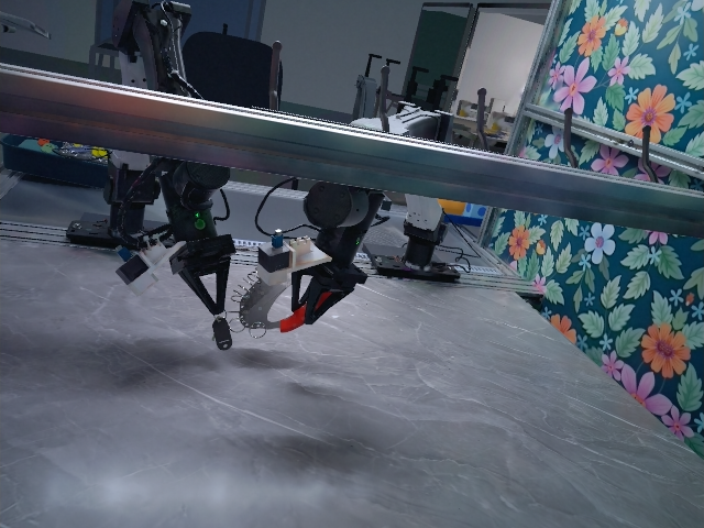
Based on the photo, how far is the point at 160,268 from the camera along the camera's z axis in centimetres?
104.5

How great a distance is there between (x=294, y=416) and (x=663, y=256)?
29.51 inches

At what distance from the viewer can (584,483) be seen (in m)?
0.735

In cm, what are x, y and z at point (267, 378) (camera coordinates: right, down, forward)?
(-11.7, 15.9, 79.7)

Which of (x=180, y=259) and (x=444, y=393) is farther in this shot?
(x=444, y=393)

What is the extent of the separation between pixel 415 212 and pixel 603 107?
0.490 meters

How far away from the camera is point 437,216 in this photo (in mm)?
1174

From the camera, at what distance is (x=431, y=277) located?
128.5cm

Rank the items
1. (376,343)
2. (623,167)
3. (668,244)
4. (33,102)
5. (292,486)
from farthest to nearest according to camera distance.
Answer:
(623,167)
(668,244)
(376,343)
(292,486)
(33,102)

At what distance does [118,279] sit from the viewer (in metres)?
0.971

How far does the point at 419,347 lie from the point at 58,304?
57.2 centimetres

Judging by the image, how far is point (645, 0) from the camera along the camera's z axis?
3.813 ft

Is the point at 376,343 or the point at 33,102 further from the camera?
the point at 376,343

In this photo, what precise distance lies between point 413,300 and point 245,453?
581 millimetres

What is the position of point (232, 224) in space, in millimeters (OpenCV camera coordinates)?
(-281, -92, 1354)

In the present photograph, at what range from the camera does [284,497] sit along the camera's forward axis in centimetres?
60.5

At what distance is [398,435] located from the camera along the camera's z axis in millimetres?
744
